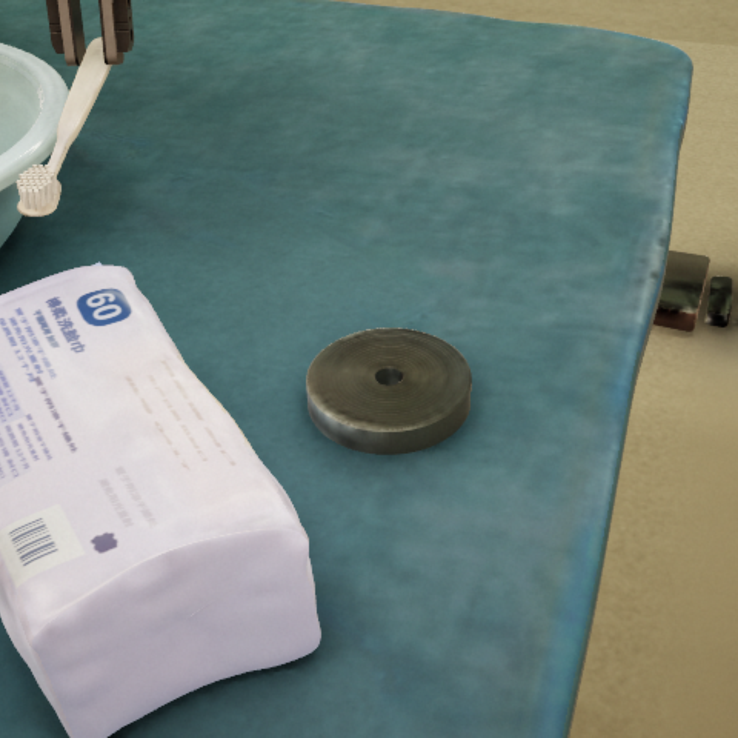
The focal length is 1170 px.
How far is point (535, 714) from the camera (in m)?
0.472
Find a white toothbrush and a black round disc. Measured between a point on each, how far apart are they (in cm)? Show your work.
White toothbrush: at (86, 86), depth ≈ 59.8 cm
Black round disc: at (389, 368), depth ≈ 62.2 cm
Offset in the image plane ≈ 21.1 cm
Depth offset = 62.2 − 59.8 = 2.4 cm
Distance = √(offset in the image plane² + depth offset²) = √(21.1² + 2.4²) = 21.2 cm
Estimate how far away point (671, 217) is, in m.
0.781
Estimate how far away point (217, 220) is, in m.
0.771
